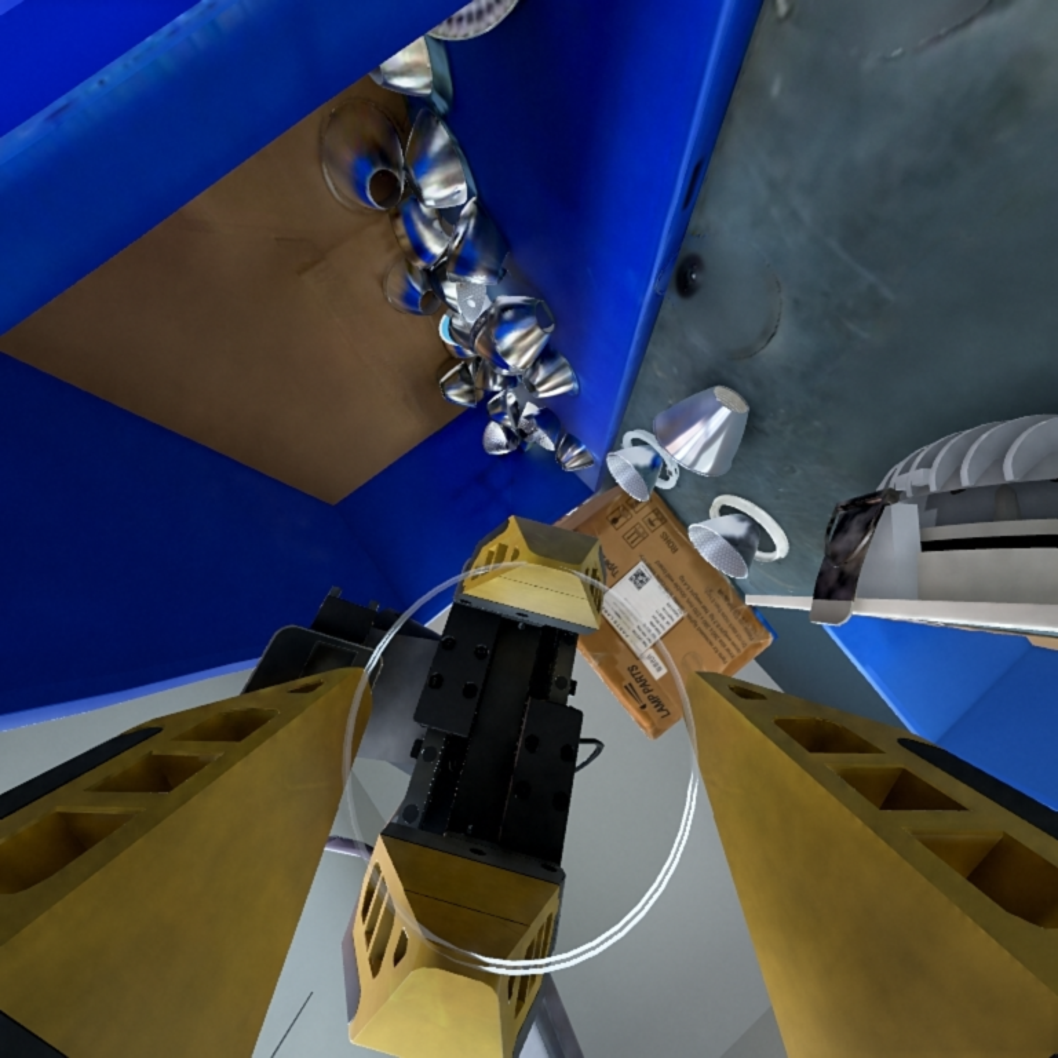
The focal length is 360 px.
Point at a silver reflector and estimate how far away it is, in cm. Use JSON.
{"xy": [689, 429], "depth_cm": 27.9}
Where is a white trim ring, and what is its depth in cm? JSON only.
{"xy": [714, 513], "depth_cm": 42.3}
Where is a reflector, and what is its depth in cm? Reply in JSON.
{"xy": [429, 139], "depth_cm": 31.2}
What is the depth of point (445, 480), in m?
0.726
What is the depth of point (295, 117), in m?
0.090
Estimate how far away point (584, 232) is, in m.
0.265
